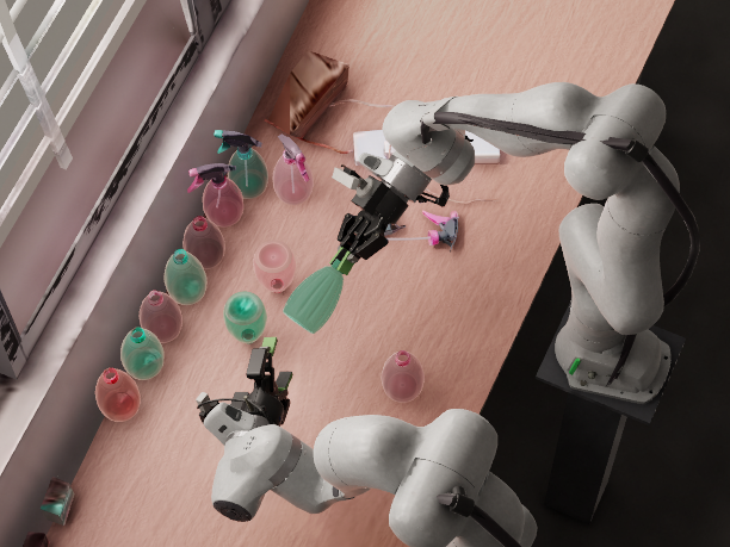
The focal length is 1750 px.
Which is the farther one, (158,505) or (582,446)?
(582,446)

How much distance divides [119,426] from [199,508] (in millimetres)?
233

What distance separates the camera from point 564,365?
11.086ft

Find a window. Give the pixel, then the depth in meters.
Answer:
(12, 347), 3.094 meters

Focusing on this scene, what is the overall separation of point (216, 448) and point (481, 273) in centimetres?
63.7

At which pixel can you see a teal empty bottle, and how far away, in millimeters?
(301, 309), 3193 millimeters

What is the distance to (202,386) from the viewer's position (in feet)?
11.116

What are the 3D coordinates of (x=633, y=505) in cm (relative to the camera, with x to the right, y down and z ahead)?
(62.2, 53.8, 404.1)

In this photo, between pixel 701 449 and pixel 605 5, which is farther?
pixel 701 449

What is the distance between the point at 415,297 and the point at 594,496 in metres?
0.722

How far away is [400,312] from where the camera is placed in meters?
3.457

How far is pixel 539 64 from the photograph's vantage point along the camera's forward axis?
373.1cm

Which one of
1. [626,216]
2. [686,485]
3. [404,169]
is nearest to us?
[626,216]

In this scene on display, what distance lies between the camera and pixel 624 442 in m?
4.115

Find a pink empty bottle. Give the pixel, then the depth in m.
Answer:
(155, 309), 3.340 m

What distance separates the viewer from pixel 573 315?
10.650 ft

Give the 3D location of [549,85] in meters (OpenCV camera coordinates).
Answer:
(0.304, -0.311, 2.881)

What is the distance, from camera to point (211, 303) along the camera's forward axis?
3474 mm

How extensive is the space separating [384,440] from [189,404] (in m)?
0.884

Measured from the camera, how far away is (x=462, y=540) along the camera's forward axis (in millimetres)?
2612
